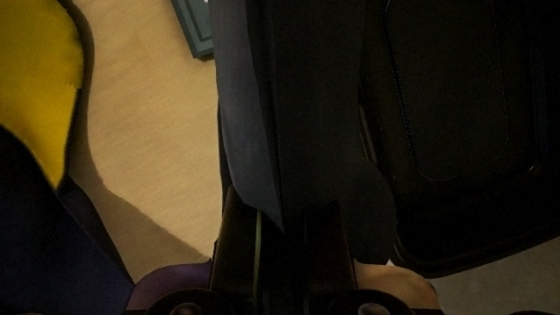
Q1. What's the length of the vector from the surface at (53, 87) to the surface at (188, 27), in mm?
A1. about 93 millimetres

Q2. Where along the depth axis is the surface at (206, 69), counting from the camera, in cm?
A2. about 29.9 centimetres

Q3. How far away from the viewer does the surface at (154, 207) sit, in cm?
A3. about 33.4 centimetres

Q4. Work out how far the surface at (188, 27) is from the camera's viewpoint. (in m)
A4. about 0.280 metres

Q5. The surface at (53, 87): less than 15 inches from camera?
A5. yep

